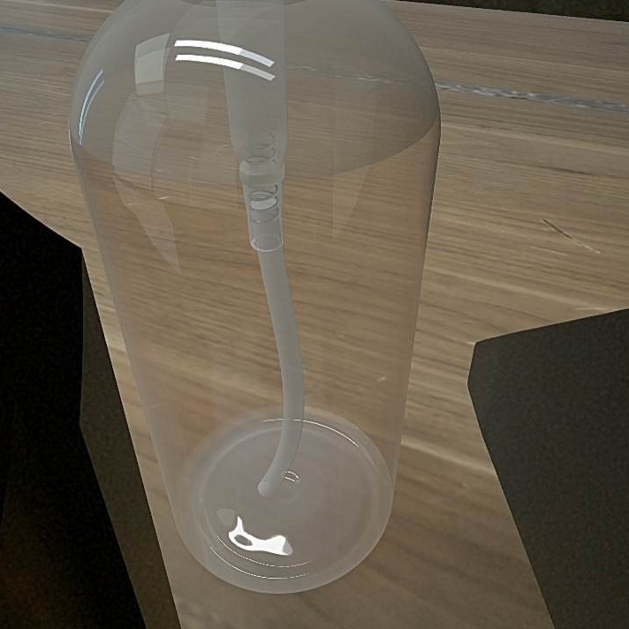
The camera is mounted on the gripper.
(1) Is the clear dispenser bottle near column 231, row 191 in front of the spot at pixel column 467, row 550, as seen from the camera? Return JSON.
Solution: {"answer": true}
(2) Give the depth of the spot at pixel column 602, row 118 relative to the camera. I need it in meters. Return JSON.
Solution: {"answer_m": 0.438}
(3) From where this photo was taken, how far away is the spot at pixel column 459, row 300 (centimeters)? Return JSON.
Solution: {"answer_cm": 27.6}
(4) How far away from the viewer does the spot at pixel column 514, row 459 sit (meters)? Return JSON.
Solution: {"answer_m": 0.099}
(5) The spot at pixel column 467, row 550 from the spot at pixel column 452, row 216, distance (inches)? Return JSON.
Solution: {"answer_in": 7.8}
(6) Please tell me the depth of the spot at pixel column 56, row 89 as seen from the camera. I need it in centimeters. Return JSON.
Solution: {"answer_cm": 49.3}
